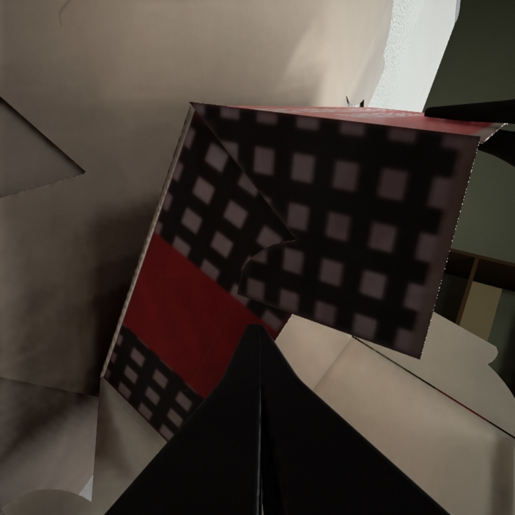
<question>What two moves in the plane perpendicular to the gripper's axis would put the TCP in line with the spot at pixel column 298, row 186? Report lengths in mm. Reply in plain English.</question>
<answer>The alignment correction needed for the spot at pixel column 298, row 186 in the gripper's frame is 12 millimetres to the right and 38 millimetres up.</answer>
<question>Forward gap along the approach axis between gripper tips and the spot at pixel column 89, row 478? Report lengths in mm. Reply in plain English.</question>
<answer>In the gripper's forward direction, the gap from the tips to the spot at pixel column 89, row 478 measures 39 millimetres.</answer>
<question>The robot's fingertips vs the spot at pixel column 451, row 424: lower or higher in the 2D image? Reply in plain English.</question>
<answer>In the 2D image, the robot's fingertips appear higher than the spot at pixel column 451, row 424.</answer>
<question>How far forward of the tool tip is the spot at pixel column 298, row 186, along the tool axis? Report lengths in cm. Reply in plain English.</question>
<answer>To be level with the spot at pixel column 298, row 186, the gripper must still advance 2 centimetres.</answer>
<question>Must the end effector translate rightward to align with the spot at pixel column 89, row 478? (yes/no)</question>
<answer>no</answer>
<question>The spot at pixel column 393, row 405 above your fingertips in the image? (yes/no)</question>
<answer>No.</answer>
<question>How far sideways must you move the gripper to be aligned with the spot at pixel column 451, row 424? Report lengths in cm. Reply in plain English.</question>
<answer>Seen from the wrist camera, the spot at pixel column 451, row 424 is offset from the fingertips by 13 centimetres to the right.</answer>
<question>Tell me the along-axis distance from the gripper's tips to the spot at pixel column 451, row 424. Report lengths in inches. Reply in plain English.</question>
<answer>The axial distance from the jaws to the spot at pixel column 451, row 424 is 3 inches.</answer>
